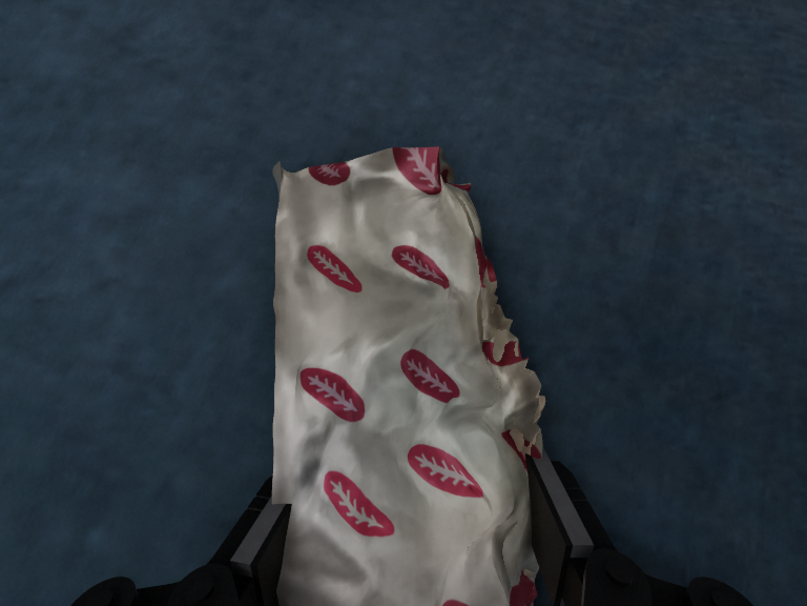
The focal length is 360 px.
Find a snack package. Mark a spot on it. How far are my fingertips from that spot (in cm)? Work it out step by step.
Where the fingertips would meet: at (417, 464), depth ≈ 12.3 cm
Snack package: at (378, 371), depth ≈ 11.1 cm
Forward = object depth − fingertip depth = 11.1 − 12.3 = -1.2 cm
Right of the fingertips ≈ -1.3 cm
Down from the fingertips ≈ -3.4 cm
Straight-line distance = √(forward² + right² + down²) = √((-1.2)² + (-1.3)² + (-3.4)²) = 3.8 cm
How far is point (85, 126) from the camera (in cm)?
16.3
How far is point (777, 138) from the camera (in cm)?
16.2
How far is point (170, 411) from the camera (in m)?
0.135
